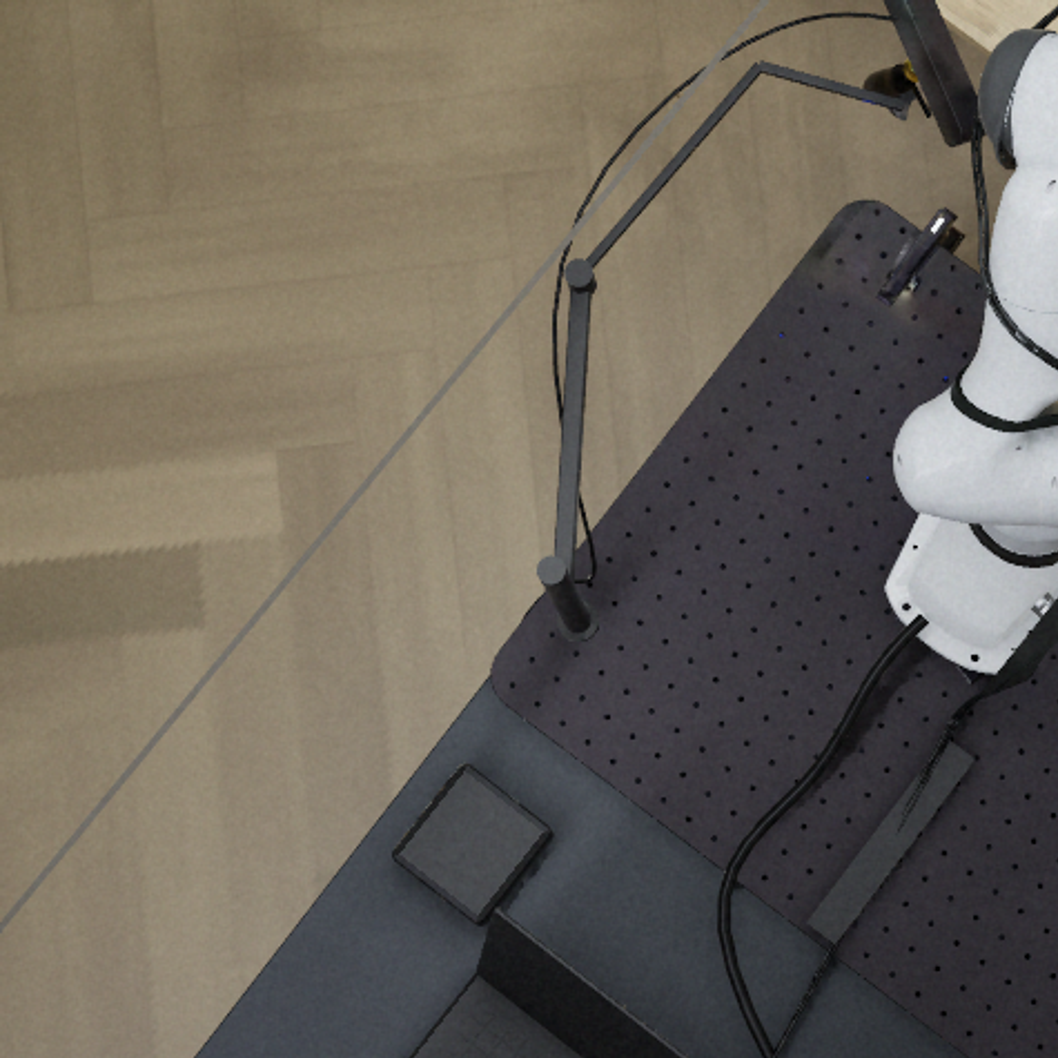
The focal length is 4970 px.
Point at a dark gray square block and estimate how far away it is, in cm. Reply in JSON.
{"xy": [439, 849], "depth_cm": 464.1}
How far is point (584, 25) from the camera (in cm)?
561.6
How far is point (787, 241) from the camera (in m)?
5.572
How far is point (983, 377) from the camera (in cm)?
425.0
